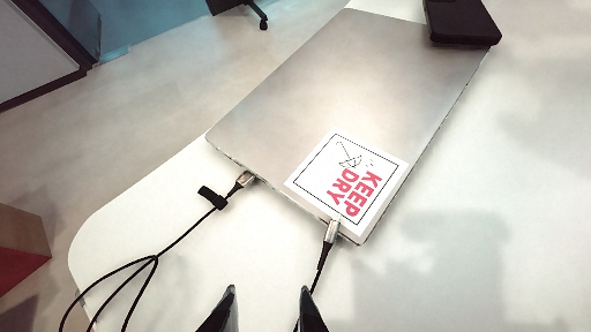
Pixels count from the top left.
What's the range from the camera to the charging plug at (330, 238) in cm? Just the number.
21.1
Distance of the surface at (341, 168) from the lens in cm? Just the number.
25.0
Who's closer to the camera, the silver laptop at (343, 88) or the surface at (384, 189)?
surface at (384, 189)
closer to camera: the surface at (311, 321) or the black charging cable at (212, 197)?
surface at (311, 321)
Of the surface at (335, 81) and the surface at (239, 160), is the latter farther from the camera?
no
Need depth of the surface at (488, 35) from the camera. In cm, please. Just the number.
29.7
